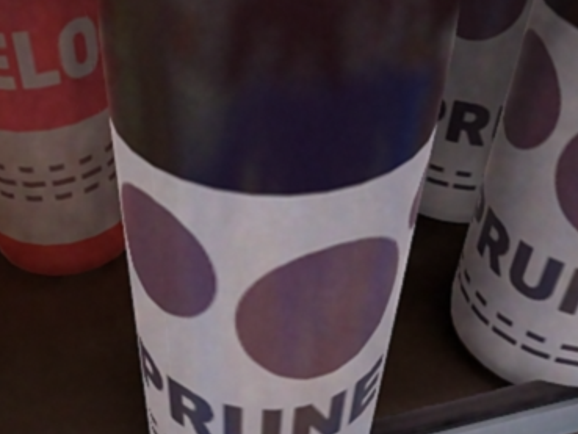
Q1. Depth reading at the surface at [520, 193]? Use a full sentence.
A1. From the look of it, the surface at [520, 193] is 20.8 centimetres from the camera.

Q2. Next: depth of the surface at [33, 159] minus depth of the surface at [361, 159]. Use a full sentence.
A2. Behind the surface at [361, 159], at a greater camera distance, sits the surface at [33, 159], by 10.9 centimetres.

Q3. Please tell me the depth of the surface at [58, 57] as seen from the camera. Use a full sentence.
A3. The surface at [58, 57] lies at roughly 21.6 centimetres from the camera.

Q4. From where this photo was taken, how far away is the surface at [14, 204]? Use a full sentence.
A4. The surface at [14, 204] is at a depth of 24.7 centimetres.

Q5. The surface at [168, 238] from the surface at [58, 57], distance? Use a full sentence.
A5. The direct distance between the surface at [168, 238] and the surface at [58, 57] works out to 10.1 centimetres.

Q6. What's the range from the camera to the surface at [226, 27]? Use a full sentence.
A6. The surface at [226, 27] lies at roughly 10.9 centimetres from the camera.

